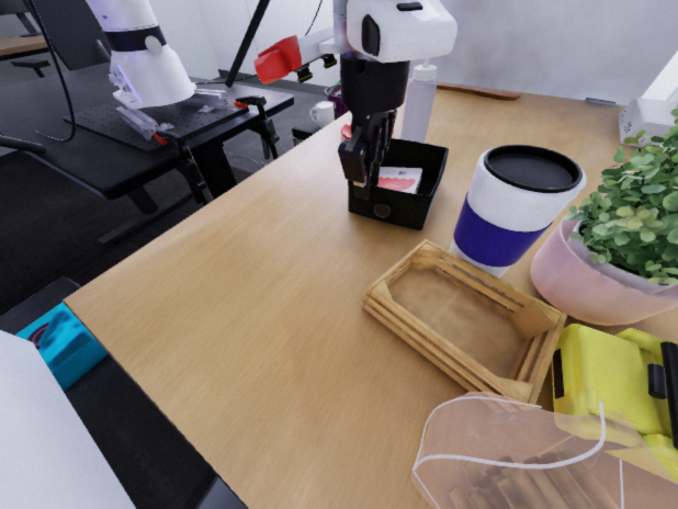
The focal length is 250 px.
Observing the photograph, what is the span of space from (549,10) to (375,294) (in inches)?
38.83

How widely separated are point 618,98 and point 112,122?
143.4 centimetres

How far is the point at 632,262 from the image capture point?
0.783 ft

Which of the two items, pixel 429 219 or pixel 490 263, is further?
pixel 429 219

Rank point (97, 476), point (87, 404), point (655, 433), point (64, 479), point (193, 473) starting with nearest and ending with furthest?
point (655, 433)
point (64, 479)
point (97, 476)
point (193, 473)
point (87, 404)

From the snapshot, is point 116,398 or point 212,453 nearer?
point 212,453

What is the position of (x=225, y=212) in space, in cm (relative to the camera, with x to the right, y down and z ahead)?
(-21.4, -8.0, 45.9)

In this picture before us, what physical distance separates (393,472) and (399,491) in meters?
0.013

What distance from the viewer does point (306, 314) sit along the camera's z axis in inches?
12.48

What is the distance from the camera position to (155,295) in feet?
1.129

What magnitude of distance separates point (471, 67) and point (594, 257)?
90.2cm

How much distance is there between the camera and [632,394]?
19.0cm

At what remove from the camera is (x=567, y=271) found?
26.9cm

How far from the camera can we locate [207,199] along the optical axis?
166.9cm

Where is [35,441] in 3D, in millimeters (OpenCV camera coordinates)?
(-261, 160, 209)

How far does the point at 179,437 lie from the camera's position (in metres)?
0.344

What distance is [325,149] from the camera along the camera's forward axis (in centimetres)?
60.2
